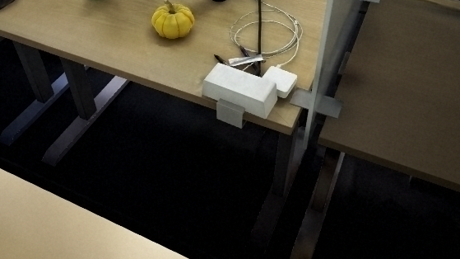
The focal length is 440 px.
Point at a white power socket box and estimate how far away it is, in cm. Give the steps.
Pixel: (238, 99)
Edges: (202, 85), (271, 110)
Apparent size = sqrt((271 - 202)**2 + (110 - 85)**2) = 73 px
True size ~ 18.8 cm
Distance = focal length * true size / apparent size = 440 * 18.8 / 73 = 113.3 cm
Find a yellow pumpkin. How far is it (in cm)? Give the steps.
Pixel: (166, 24)
Edges: (155, 11), (189, 30)
Apparent size = sqrt((189 - 155)**2 + (30 - 11)**2) = 39 px
True size ~ 12.1 cm
Distance = focal length * true size / apparent size = 440 * 12.1 / 39 = 136.5 cm
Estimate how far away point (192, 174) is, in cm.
196.6
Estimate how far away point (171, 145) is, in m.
2.09
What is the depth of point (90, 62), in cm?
129.4
